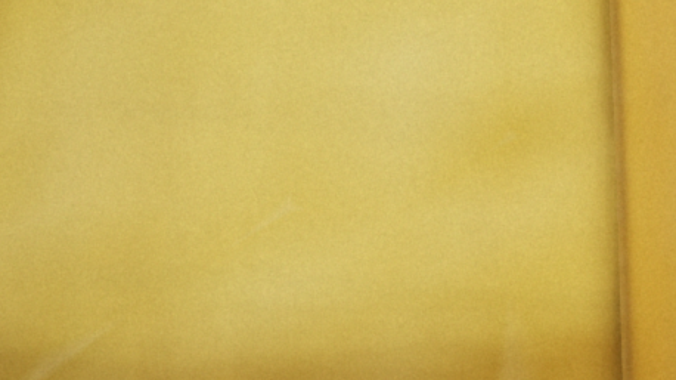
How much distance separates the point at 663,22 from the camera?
0.061m

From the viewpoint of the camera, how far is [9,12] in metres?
0.077

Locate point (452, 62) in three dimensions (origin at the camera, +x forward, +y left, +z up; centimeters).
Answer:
(7.8, -0.8, 0.9)

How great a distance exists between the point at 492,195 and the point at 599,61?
13 mm

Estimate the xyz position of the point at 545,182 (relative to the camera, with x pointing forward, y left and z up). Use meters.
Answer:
(0.075, -0.013, 0.000)

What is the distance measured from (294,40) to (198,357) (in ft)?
0.074

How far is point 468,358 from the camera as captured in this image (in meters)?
0.070

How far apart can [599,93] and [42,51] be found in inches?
1.46

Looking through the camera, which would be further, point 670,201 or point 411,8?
point 411,8

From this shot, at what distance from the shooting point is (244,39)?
77mm

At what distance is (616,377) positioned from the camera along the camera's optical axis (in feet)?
0.229

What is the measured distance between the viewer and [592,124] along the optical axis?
0.251 ft

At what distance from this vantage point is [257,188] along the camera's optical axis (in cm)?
7.3

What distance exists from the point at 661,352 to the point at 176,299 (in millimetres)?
29

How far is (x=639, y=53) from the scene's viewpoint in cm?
6.9

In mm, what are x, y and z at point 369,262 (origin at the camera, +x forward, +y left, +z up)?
(72, -2, -4)

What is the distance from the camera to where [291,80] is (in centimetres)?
7.6
